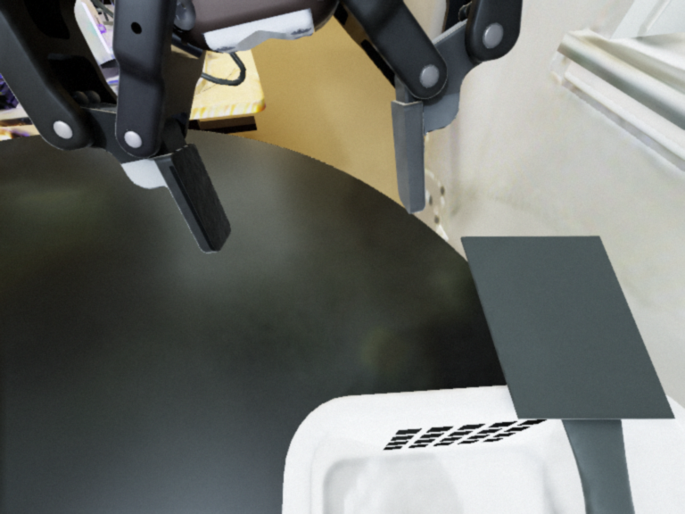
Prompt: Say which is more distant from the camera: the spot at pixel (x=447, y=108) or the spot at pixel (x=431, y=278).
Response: the spot at pixel (x=431, y=278)

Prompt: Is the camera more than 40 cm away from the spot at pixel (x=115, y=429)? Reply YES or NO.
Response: NO

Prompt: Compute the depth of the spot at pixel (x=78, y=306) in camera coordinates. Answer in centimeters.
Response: roughly 29.2 cm

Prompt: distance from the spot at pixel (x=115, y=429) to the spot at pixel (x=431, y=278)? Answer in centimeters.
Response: roughly 31.7 cm

